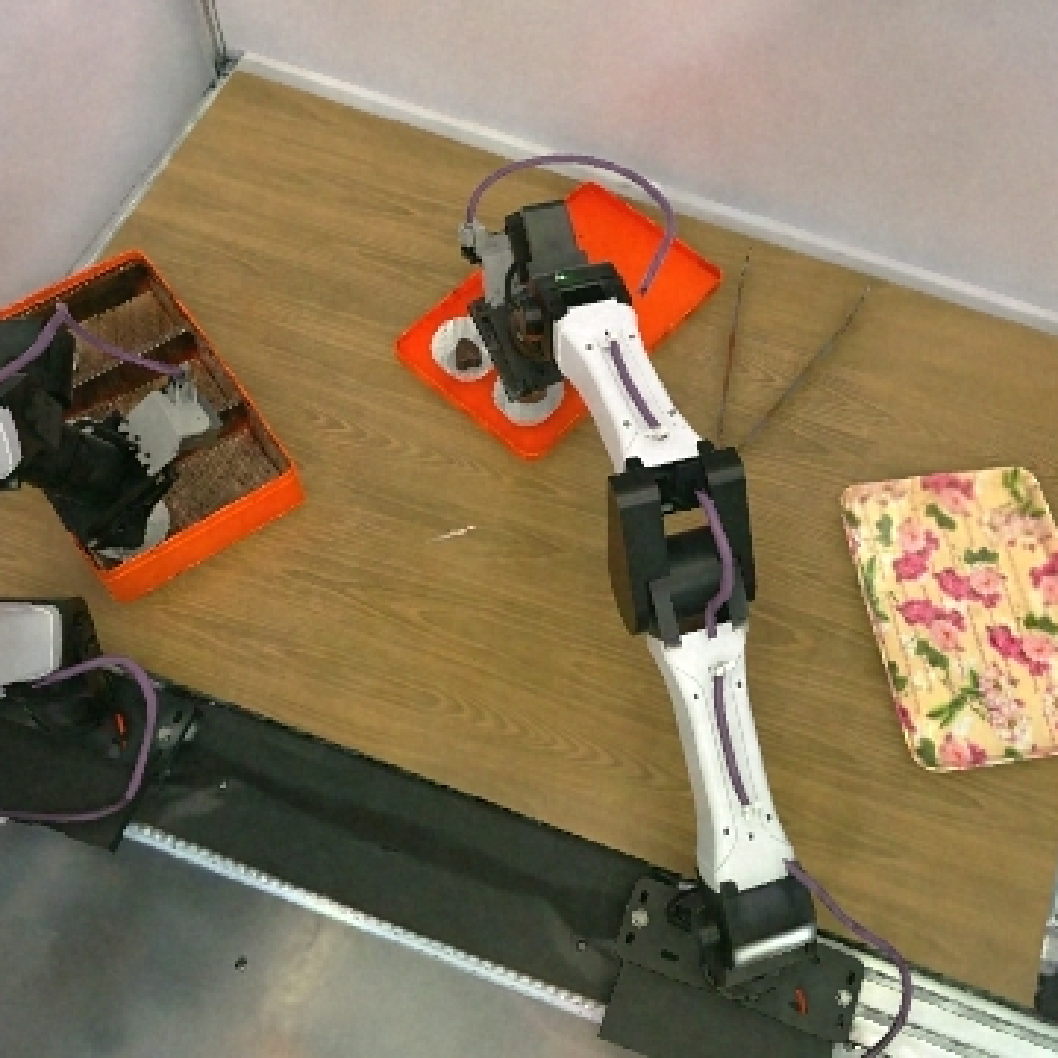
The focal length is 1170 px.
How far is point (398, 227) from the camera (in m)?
1.309
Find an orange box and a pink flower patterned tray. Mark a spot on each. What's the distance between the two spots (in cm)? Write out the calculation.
Orange box: pixel (127, 589), depth ≈ 106.9 cm
Pink flower patterned tray: pixel (991, 556), depth ≈ 116.9 cm
Gap in the image plane ≈ 82.1 cm
Depth gap = 116.9 - 106.9 = 10.0 cm
Straight-line distance = √(gap in the image plane² + depth gap²) = √(82.1² + 10.0²) = 82.7 cm
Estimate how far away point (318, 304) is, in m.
1.254
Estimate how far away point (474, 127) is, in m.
1.399
